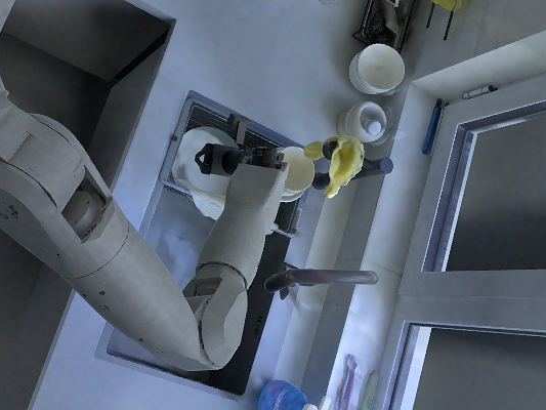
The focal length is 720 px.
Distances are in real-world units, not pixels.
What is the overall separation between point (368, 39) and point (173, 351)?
116.7cm

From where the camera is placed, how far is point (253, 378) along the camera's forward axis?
5.633 ft

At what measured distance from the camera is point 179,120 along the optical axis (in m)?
1.686

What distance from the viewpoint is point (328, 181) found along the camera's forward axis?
5.897ft

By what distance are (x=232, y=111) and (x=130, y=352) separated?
653 millimetres

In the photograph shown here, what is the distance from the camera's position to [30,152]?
807 millimetres

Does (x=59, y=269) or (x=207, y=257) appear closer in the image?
(x=59, y=269)

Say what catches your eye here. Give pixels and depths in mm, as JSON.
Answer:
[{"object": "sink dish rack", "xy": [180, 131], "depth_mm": 1684}, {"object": "yellow cloth", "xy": [347, 168], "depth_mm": 1575}]

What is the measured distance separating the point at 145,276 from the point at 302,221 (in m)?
0.909

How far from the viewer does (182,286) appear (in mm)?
1877

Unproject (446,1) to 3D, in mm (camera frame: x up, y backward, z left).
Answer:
(497, -1757, -423)

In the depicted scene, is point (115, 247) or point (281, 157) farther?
point (281, 157)

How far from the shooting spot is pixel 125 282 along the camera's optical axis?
93.0 centimetres

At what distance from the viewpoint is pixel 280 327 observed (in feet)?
5.791

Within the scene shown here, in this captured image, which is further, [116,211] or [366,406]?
[366,406]

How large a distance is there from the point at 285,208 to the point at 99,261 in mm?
1031

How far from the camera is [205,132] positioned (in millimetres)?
1811

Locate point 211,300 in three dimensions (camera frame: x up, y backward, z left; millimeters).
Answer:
(-151, -1129, 97)
